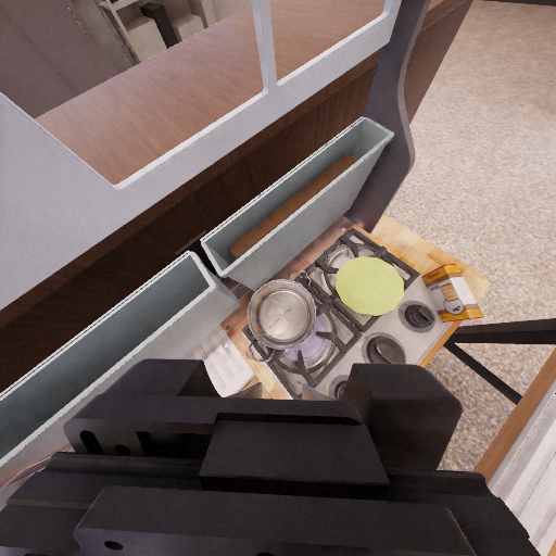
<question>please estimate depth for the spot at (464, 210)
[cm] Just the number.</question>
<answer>89.4</answer>
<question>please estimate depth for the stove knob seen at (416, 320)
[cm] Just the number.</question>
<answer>23.8</answer>
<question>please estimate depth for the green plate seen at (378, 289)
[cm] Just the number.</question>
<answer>25.0</answer>
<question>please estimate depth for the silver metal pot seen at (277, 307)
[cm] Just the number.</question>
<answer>26.3</answer>
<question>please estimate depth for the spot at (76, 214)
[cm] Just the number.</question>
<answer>9.0</answer>
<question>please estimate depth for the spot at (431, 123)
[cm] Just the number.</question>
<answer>116.1</answer>
